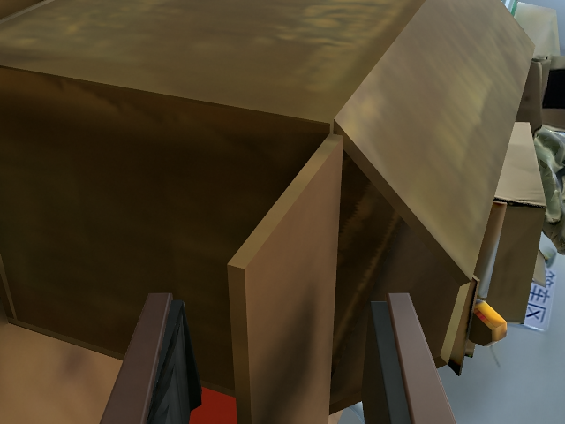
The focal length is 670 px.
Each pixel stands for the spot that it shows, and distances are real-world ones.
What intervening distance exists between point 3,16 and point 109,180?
0.191 ft

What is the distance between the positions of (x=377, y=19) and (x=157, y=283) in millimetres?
85

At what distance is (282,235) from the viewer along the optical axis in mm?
100

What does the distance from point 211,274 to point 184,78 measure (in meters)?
0.045

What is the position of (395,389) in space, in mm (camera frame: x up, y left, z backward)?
(-28, -17, -104)

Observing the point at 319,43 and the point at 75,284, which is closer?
the point at 319,43

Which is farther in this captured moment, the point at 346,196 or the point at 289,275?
the point at 346,196

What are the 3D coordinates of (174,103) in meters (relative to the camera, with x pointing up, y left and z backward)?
(0.021, 0.021, -0.131)

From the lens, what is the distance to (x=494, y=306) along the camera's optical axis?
1773 mm

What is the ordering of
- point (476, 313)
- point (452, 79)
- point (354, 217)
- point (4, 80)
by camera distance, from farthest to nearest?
point (476, 313) → point (354, 217) → point (452, 79) → point (4, 80)

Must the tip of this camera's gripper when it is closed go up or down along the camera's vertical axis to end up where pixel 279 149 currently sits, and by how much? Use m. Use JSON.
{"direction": "up", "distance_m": 0.038}

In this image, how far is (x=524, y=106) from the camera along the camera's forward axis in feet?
6.325

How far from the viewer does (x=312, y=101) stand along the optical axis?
0.420ft

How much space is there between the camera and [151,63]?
0.474 feet

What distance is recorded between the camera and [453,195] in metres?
0.140

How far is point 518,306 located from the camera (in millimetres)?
1771

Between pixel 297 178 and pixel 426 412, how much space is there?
41 millimetres

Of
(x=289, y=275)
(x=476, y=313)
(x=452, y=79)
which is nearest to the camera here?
(x=289, y=275)

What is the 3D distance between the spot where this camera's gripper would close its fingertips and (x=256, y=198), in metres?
0.030

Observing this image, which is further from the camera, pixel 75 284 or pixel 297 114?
pixel 75 284

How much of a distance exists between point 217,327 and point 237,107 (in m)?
0.060

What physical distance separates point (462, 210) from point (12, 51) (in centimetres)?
10.5

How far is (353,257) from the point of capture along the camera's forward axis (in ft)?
0.715

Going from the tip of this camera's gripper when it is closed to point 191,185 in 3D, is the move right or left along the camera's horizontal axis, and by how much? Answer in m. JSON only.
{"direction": "left", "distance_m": 0.019}

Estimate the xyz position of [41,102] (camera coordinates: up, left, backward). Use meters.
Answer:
(0.024, 0.052, -0.145)

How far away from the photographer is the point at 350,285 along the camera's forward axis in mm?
206

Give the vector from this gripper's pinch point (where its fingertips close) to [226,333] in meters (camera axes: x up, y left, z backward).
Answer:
(-0.003, 0.013, -0.032)
